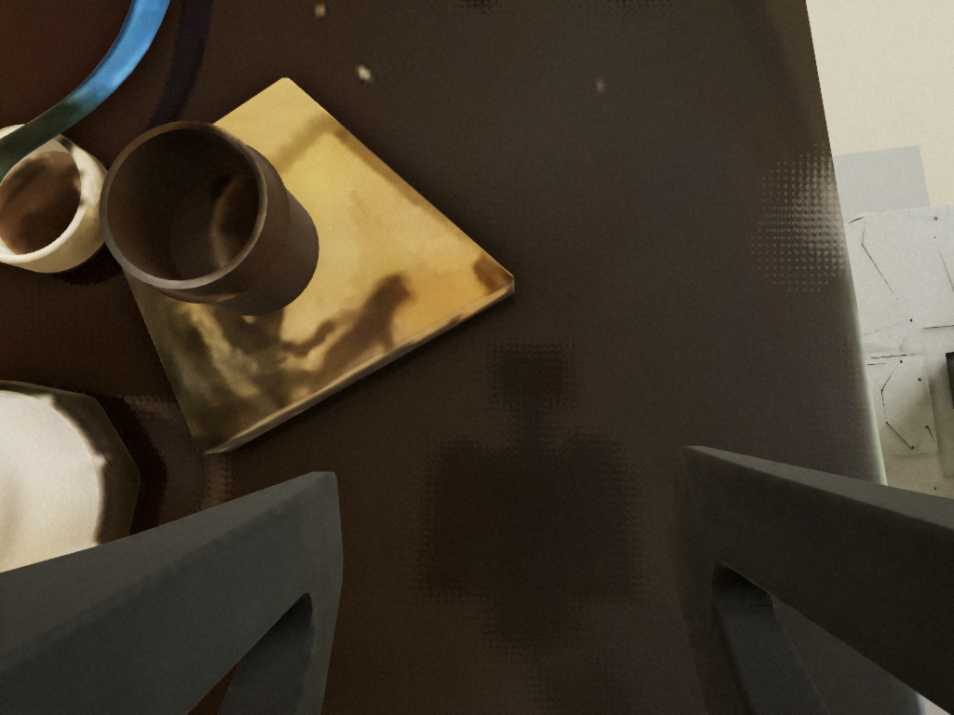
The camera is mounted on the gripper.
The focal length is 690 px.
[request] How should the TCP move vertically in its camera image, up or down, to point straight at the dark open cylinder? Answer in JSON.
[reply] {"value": "up"}
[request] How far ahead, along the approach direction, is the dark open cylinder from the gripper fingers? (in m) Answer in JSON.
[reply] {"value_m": 0.080}
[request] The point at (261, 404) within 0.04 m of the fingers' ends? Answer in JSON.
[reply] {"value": false}
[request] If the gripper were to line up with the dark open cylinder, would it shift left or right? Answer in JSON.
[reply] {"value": "left"}
